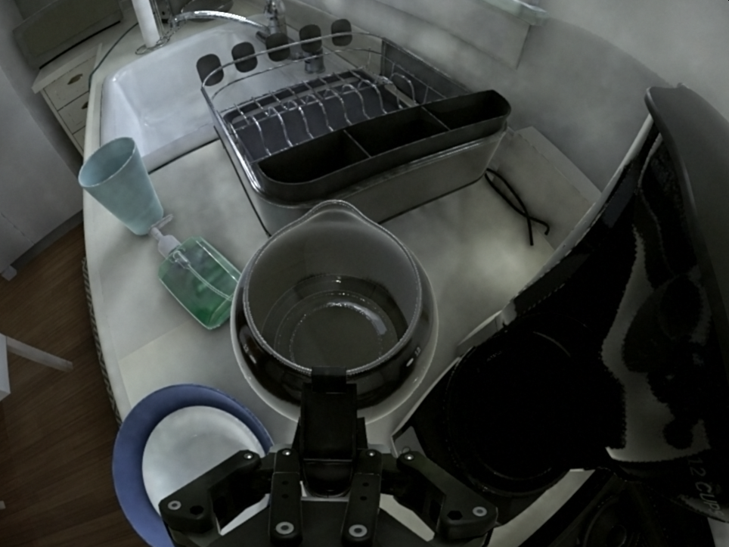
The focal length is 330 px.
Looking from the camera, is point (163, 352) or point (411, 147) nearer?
point (411, 147)

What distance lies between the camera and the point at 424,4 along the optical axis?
0.423 meters

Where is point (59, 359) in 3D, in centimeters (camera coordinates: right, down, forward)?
(-139.3, 36.7, 103.5)

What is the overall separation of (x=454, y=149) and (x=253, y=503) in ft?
1.107

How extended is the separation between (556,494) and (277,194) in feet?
1.415

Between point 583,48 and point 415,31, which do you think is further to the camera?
point 415,31

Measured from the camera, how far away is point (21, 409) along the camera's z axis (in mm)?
957

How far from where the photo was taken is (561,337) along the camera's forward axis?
0.306 metres

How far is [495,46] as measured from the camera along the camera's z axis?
376 millimetres

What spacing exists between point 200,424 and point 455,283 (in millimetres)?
329

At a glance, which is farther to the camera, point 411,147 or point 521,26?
point 521,26

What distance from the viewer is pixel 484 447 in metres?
0.261

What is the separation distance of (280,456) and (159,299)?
12.52 inches

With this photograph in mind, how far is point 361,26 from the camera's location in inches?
23.46

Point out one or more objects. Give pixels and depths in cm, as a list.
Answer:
- coffee pot (355, 337): 30.5 cm
- white paper towel roll (144, 10): 64.2 cm
- cutlery caddy (374, 136): 32.1 cm
- dish rack (469, 163): 35.1 cm

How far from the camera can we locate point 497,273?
1.336 ft

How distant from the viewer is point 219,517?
0.364 feet

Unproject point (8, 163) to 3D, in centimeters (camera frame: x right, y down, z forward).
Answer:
(-173.3, -60.1, 90.7)
